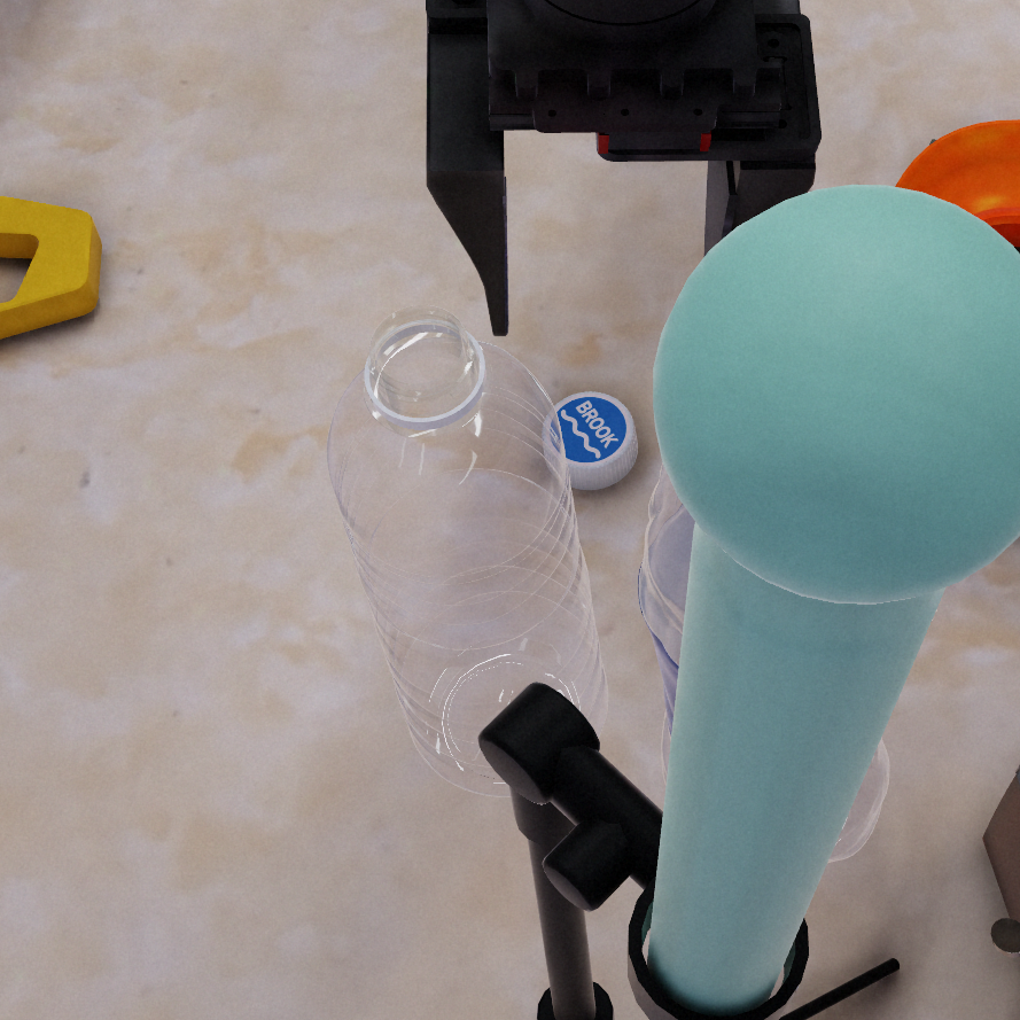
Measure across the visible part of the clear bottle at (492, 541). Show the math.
Actual size ≈ 6.1 cm
Opposite edges: (360, 580), (575, 517)
Size in the image = √((575 - 360)² + (580 - 517)²) = 224 px
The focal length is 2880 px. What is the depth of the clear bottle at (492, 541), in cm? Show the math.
Distance from the camera = focal length × actual size / size in the image = 2880 × 6.1 / 224 = 78.4 cm
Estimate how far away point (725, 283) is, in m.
0.317
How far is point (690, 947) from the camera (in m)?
0.495
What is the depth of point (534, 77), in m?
0.786
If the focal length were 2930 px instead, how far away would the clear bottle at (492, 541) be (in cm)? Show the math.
Distance from the camera = focal length × actual size / size in the image = 2930 × 6.1 / 224 = 79.8 cm
